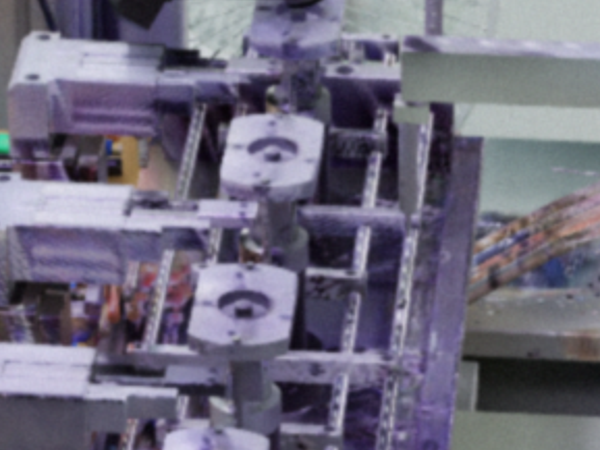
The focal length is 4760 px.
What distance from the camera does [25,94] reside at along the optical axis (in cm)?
257.7

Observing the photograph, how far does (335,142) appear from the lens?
2.740 meters

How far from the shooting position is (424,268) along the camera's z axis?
8.883ft

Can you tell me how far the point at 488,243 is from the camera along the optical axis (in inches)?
117.04

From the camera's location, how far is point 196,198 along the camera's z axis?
277.8cm

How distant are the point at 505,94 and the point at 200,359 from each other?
1.441 feet

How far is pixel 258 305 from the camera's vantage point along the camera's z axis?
2399 mm

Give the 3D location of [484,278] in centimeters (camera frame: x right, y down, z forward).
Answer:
(11.5, 3.4, 295.6)

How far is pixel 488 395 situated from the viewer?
9.861 ft

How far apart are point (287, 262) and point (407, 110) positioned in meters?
0.394

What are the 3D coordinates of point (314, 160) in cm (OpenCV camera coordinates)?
(0.8, -3.4, 251.1)

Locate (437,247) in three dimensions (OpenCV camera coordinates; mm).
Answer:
(79, 13, 2728)

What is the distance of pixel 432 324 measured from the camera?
8.604 feet

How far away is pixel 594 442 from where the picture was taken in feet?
9.511

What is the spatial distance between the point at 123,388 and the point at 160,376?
0.092ft

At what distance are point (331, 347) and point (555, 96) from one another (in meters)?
0.519
